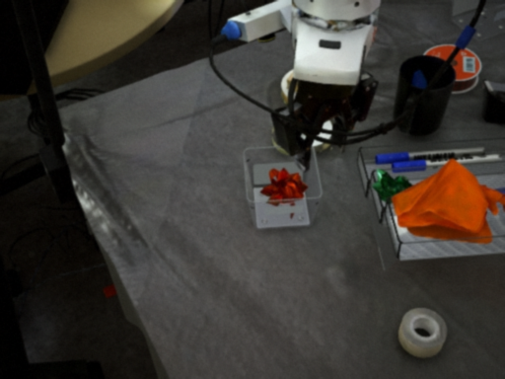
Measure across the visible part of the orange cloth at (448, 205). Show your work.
Physical span ≈ 9.4 cm
Edge pixels: (427, 237), (471, 173)
Apparent span = √((471 − 427)² + (237 − 173)²) = 78 px
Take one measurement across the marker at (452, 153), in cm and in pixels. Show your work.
Physical span ≈ 11.6 cm
Edge pixels: (409, 156), (485, 151)
Apparent span = √((485 − 409)² + (156 − 151)²) = 76 px
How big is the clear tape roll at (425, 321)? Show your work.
Physical span ≈ 5.8 cm
Edge pixels: (414, 356), (430, 310)
Apparent span = √((430 − 414)² + (356 − 310)²) = 49 px
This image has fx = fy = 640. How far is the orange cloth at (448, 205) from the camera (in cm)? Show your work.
Distance from the camera = focal length × physical span ÷ apparent span = 640 × 9.4 ÷ 78 = 77.1 cm
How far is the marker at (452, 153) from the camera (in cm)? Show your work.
Distance from the camera = focal length × physical span ÷ apparent span = 640 × 11.6 ÷ 76 = 97.7 cm
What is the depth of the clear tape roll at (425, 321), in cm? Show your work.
Distance from the camera = focal length × physical span ÷ apparent span = 640 × 5.8 ÷ 49 = 75.8 cm
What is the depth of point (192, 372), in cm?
75.5
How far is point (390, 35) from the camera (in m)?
1.18
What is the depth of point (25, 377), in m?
1.08
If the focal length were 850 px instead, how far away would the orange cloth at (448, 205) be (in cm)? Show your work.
Distance from the camera = focal length × physical span ÷ apparent span = 850 × 9.4 ÷ 78 = 102.4 cm
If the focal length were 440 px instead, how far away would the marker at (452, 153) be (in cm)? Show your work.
Distance from the camera = focal length × physical span ÷ apparent span = 440 × 11.6 ÷ 76 = 67.2 cm
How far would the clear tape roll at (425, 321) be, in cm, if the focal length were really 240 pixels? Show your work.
Distance from the camera = focal length × physical span ÷ apparent span = 240 × 5.8 ÷ 49 = 28.4 cm
